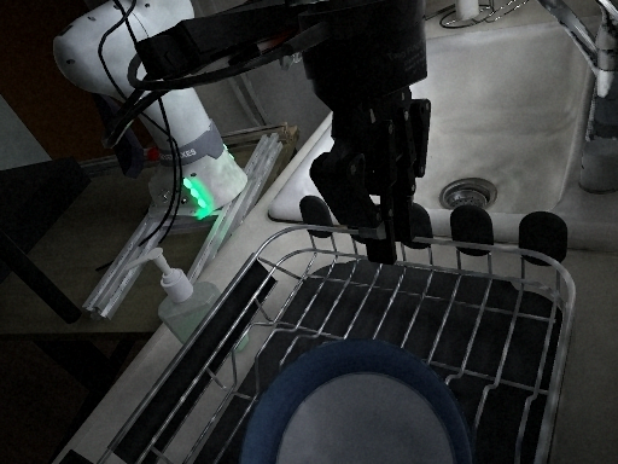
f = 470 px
The distance from the camera to the chrome faucet spout at (579, 39) is seven hundred six millimetres.
The 3D distance between the surface at (546, 57) and the chrome faucet spout at (579, 39) comes to two hundred seventy millimetres.
The depth gap between the surface at (314, 361) and the farther dish rack at (487, 346) is eighty-two millimetres.
The z-distance from the camera to the surface at (274, 202) is seven hundred eighty-three millimetres.
Measured from the camera, the farther of the surface at (410, 377) and the surface at (546, 57) is the surface at (546, 57).
The dish rack at (487, 346) and the surface at (410, 377) sit about one hundred thirty-six millimetres from each other.
